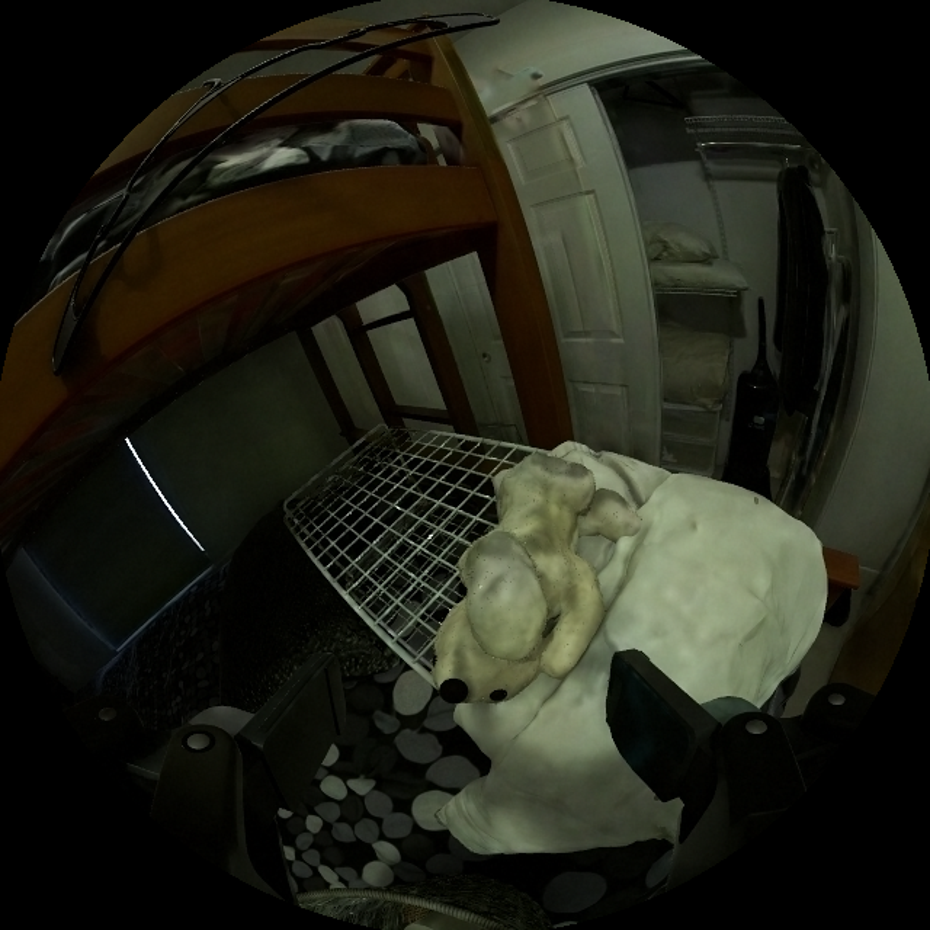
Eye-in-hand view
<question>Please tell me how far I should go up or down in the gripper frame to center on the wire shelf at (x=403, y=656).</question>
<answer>7.6 centimeters down</answer>
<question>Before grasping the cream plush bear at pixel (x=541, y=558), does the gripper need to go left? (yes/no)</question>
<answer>no</answer>
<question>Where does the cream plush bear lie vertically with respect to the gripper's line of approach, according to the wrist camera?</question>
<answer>1.1 centimeters up</answer>
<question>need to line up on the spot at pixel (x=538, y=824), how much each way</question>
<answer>4.3 centimeters to the right, 16.1 centimeters down</answer>
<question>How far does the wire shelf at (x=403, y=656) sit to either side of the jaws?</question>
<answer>4.9 centimeters to the left</answer>
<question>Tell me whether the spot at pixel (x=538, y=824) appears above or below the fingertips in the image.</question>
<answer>below</answer>
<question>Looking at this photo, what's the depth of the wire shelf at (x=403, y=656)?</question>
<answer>approximately 21.3 centimeters</answer>
